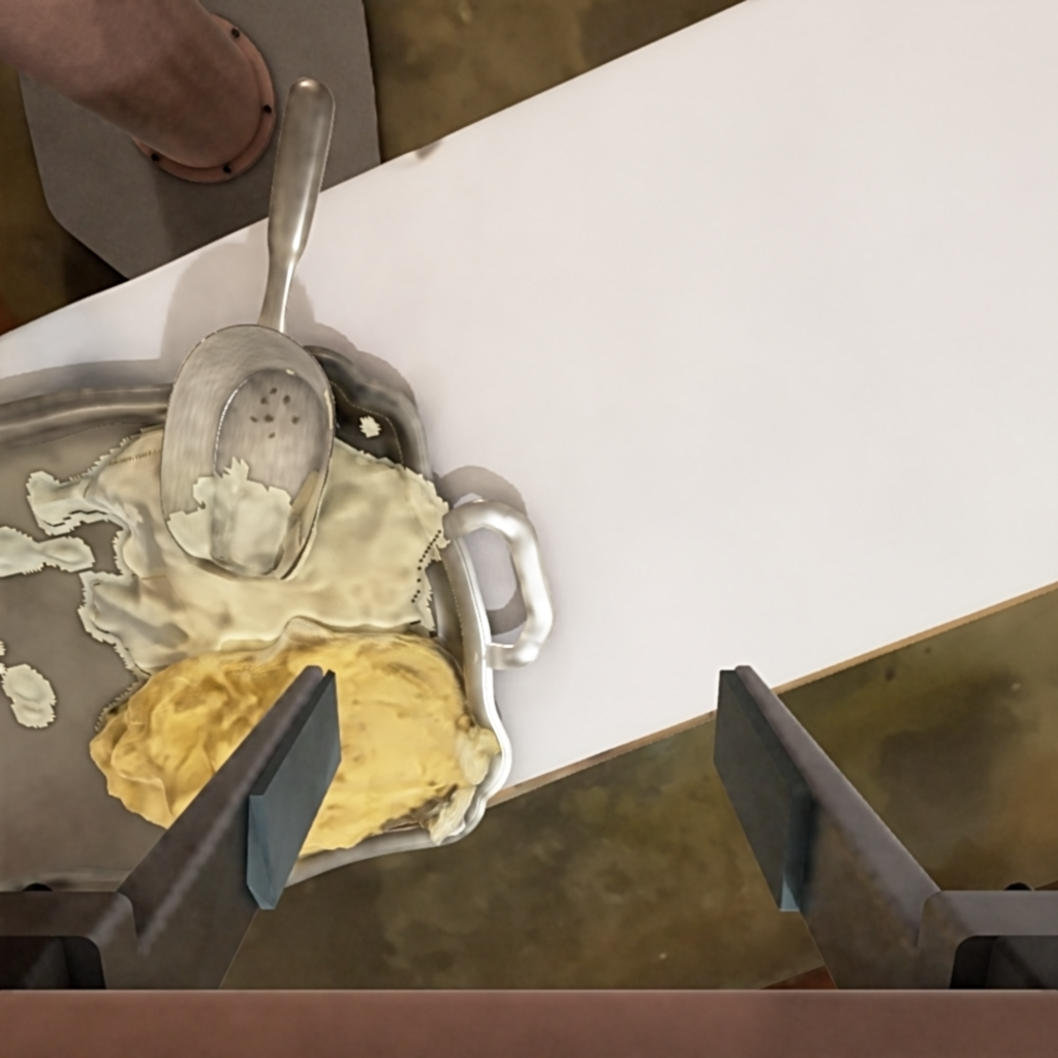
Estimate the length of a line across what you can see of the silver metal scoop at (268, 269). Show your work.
True size ~ 25.9 cm
Edge pixels: (231, 571), (292, 83)
Size in pixels = sqrt((292 - 231)**2 + (571 - 83)**2) = 492 px
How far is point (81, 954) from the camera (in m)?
0.072
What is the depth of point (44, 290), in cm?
109.0
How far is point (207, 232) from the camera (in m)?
1.048
